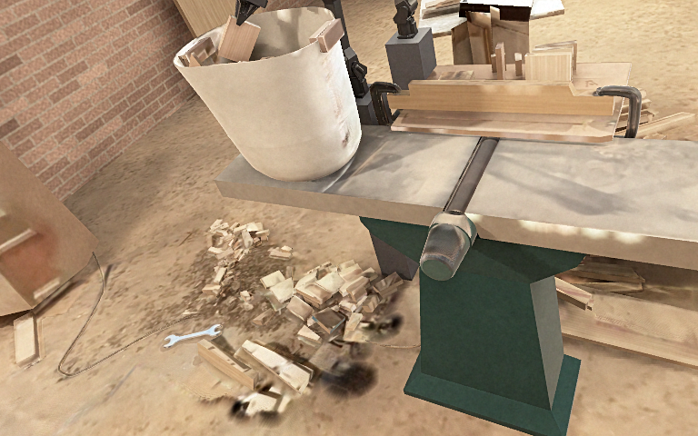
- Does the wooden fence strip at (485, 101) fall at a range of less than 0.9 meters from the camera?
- no
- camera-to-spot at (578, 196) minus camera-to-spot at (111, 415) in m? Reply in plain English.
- Around -0.91 meters, I think.
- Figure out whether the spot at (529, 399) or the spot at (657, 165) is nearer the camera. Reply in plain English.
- The spot at (657, 165).
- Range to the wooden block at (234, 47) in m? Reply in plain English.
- About 1.38 meters from the camera.
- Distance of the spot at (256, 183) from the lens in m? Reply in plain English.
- I'd estimate 1.46 meters.
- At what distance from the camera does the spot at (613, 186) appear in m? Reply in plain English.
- Around 1.10 meters.
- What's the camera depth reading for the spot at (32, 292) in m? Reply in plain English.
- Roughly 2.43 meters.
